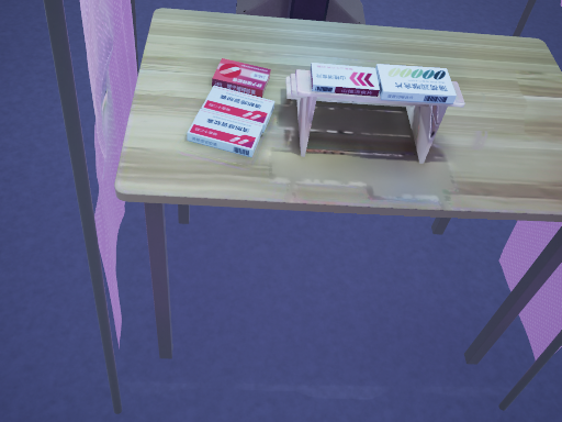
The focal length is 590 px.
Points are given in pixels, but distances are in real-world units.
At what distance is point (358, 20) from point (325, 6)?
282 millimetres

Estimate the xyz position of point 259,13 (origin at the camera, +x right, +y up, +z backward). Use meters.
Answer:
(-0.077, 0.712, -2.136)

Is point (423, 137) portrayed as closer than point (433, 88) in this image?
No

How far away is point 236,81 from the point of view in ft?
4.10

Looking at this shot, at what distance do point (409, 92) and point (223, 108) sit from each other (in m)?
0.38

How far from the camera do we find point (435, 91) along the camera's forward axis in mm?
1041

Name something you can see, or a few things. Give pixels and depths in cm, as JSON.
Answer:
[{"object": "wooden tiered shelf", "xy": [301, 90], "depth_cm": 103.3}]

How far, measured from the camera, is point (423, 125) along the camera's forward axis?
117.6cm

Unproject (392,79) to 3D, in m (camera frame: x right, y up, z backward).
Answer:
(0.198, 0.233, -1.049)

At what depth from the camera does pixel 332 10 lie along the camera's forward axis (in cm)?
214.1

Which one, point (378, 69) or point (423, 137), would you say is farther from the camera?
point (423, 137)

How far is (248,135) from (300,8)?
3.145ft

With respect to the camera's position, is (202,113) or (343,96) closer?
(343,96)

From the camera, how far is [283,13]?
214.0 cm

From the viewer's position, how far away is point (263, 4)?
2.12 m

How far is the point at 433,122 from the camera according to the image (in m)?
1.12

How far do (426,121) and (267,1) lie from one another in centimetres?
116.6

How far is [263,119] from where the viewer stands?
1.18 metres
